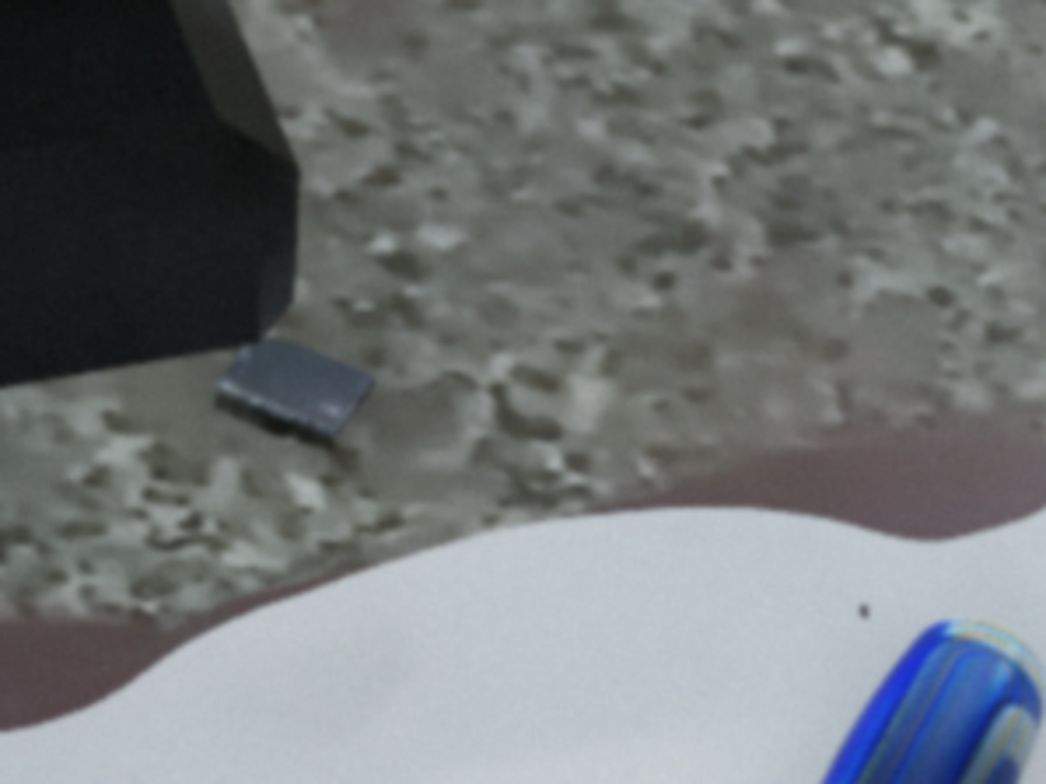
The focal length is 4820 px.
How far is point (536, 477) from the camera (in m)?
0.674
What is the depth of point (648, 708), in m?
0.645
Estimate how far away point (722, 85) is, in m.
0.725
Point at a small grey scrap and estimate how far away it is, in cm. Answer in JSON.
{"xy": [323, 390], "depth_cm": 68.2}
